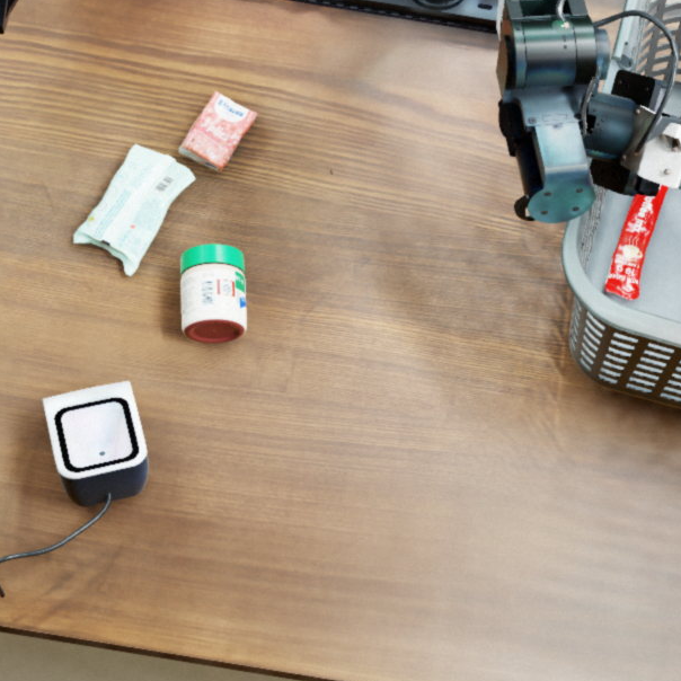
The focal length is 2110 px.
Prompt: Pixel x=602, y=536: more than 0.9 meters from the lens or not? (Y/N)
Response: Y

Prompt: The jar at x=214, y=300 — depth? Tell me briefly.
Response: Approximately 2.10 meters.

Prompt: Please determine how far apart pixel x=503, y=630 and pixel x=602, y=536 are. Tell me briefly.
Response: Best guess: 0.14 meters.

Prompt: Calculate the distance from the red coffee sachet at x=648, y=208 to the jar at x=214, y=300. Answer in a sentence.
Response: I get 0.47 meters.

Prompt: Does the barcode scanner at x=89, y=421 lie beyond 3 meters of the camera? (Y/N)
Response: N

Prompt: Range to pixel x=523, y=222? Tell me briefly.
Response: 2.22 meters, roughly.

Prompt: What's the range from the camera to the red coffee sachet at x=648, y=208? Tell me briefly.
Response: 2.20 meters or so.

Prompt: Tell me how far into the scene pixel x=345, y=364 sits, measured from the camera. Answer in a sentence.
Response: Its depth is about 2.15 meters.

